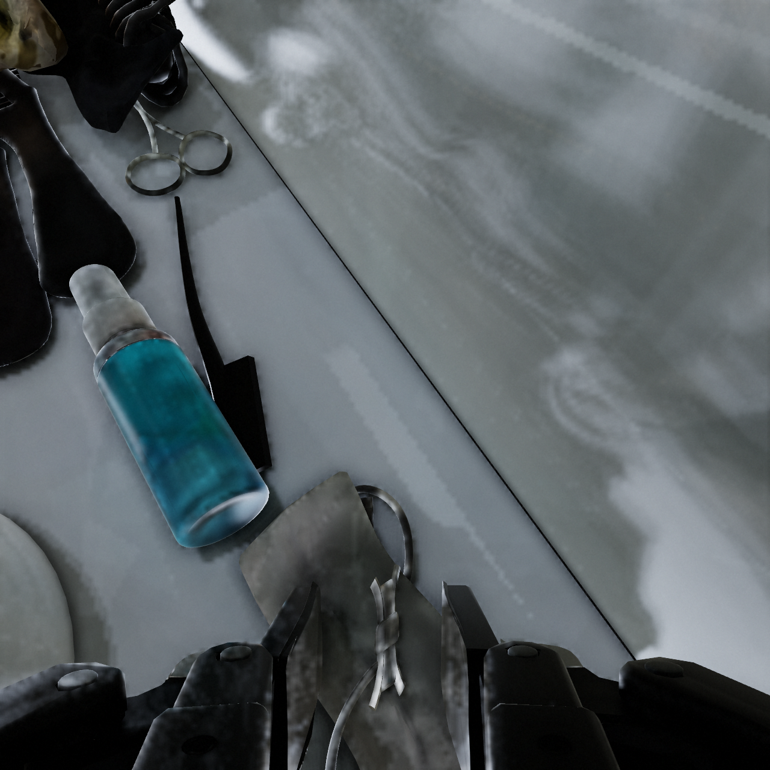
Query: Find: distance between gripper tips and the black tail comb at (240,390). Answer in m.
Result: 0.092 m
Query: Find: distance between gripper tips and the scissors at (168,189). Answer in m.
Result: 0.195 m
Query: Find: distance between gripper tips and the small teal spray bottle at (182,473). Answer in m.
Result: 0.064 m
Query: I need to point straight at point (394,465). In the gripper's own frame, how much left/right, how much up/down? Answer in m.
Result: right 0.004 m / up 0.033 m
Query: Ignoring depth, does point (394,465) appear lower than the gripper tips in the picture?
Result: no
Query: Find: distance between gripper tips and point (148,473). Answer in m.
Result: 0.074 m
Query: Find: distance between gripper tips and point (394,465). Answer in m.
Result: 0.059 m
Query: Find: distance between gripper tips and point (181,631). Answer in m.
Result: 0.060 m
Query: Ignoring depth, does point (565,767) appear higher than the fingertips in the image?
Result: no
